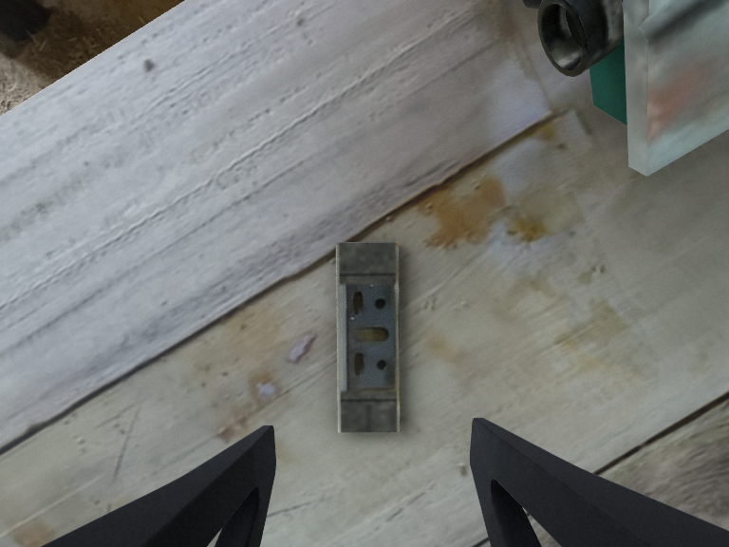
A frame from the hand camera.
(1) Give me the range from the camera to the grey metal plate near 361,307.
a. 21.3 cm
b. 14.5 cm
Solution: b
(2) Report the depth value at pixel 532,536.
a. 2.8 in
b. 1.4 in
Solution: a
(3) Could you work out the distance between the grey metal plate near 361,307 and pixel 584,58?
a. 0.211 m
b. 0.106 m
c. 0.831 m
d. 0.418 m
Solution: b
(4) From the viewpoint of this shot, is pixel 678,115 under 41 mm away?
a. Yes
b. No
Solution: b
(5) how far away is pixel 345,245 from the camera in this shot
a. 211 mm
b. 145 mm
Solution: b
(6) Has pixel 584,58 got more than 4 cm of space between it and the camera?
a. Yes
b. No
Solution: a
